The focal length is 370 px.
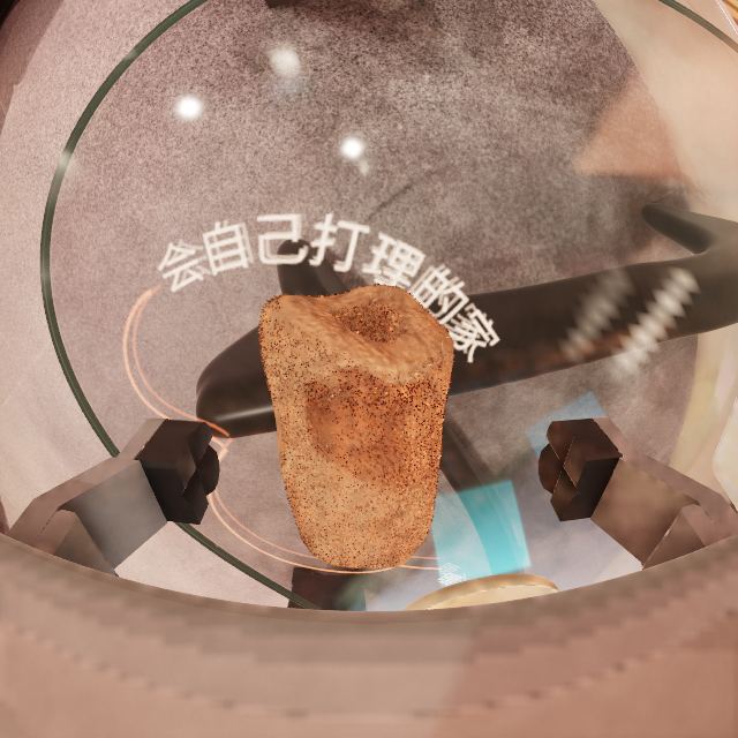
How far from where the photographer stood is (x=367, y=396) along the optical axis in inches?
6.26

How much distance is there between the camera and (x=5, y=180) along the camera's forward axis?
42.7 cm

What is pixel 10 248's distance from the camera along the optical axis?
1.624ft

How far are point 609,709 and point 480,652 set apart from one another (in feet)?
0.046

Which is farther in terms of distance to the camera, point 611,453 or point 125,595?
point 611,453

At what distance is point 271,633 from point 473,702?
0.019m

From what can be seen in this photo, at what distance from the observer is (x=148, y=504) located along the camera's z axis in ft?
0.211

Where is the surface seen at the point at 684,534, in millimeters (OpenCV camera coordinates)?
(53, 28, 43)

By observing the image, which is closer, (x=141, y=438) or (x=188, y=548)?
(x=141, y=438)

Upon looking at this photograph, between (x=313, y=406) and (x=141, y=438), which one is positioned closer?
(x=141, y=438)

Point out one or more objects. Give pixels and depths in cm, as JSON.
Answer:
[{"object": "brown block", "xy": [359, 347], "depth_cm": 15.1}]

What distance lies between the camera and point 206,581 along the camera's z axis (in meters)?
0.986

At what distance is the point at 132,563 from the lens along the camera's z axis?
38.13 inches

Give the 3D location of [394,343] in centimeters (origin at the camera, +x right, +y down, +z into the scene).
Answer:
(1.1, -1.1, 15.8)

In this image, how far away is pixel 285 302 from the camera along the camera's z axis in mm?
156

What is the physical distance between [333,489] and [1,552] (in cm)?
16.9

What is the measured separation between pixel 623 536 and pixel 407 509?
0.516 ft

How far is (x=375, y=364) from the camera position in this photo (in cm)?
14.7
